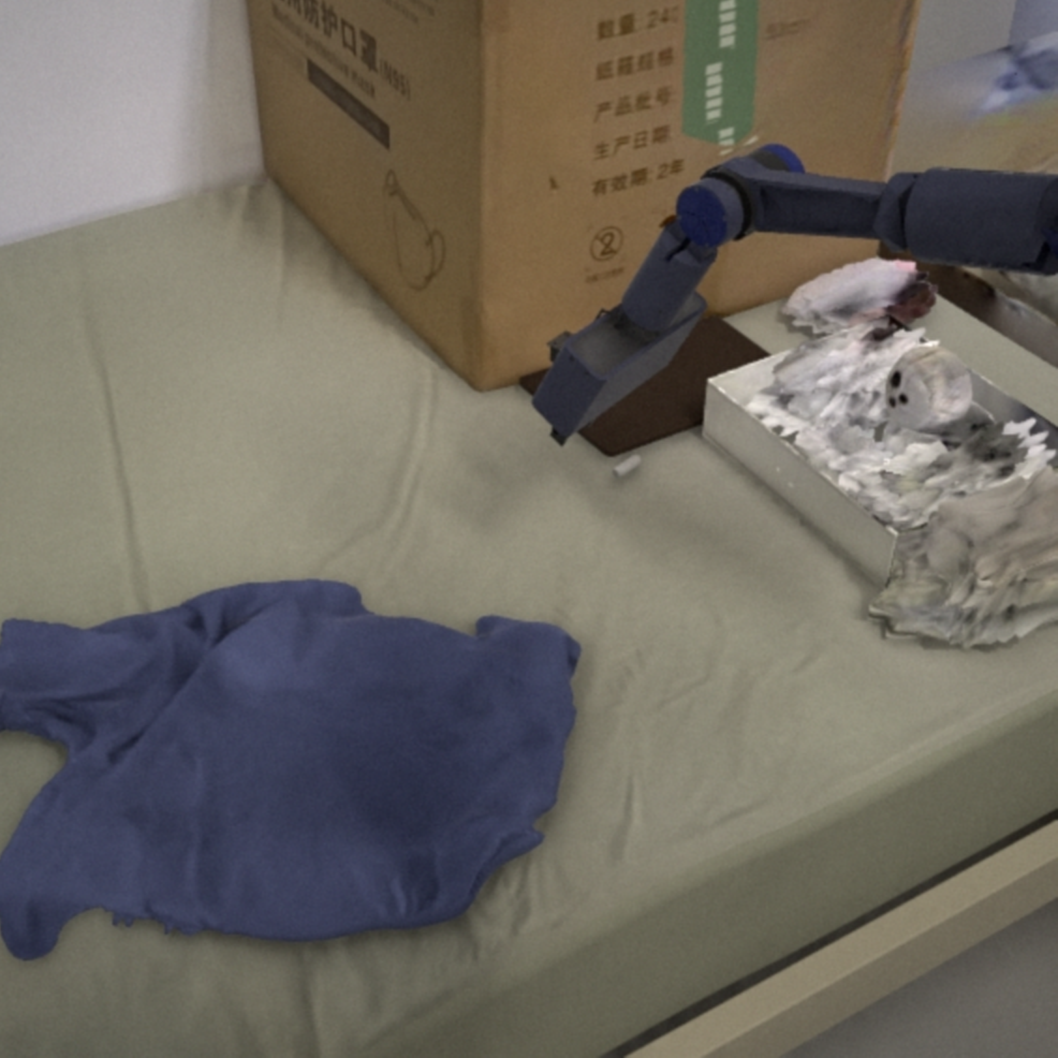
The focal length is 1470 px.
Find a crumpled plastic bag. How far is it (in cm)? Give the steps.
Pixel: (942, 579)
Edge pixels: (962, 499), (962, 645)
Apparent span = 645 - 499 = 146 px
Physical span ≈ 12.3 cm
Distance from the camera = focal length × physical span / apparent span = 1470 × 12.3 / 146 = 123.8 cm
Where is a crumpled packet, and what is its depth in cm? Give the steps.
Pixel: (845, 306)
Edge pixels: (786, 304), (935, 285)
Apparent span = √((935 - 786)² + (304 - 285)²) = 150 px
Physical span ≈ 17.6 cm
Distance from the camera = focal length × physical span / apparent span = 1470 × 17.6 / 150 = 172.5 cm
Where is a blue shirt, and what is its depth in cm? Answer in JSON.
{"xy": [225, 751], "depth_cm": 116.2}
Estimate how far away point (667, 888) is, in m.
1.070
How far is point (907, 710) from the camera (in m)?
1.193
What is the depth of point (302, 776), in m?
1.134
